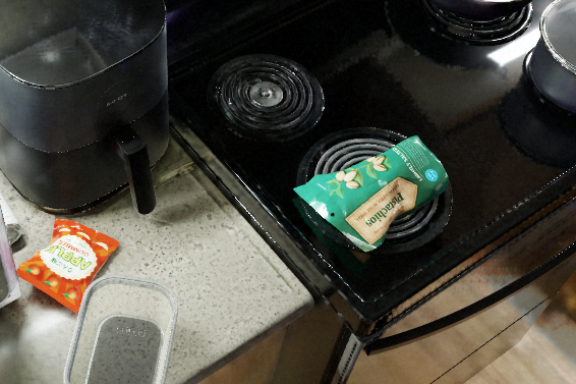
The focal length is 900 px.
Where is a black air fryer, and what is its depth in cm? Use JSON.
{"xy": [37, 90], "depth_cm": 115.3}
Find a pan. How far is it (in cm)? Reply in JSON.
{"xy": [453, 3], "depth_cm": 152.0}
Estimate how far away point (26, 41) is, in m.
1.180
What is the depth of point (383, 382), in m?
1.552
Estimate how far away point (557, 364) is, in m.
2.216
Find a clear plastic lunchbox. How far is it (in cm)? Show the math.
Location: (110, 317)
Edges: (72, 337), (169, 356)
Size in the image = √((169 - 72)² + (356 - 337)²) = 99 px
Physical size ≈ 13.0 cm
Distance = focal length × physical size / size in the image = 900 × 13.0 / 99 = 118.2 cm
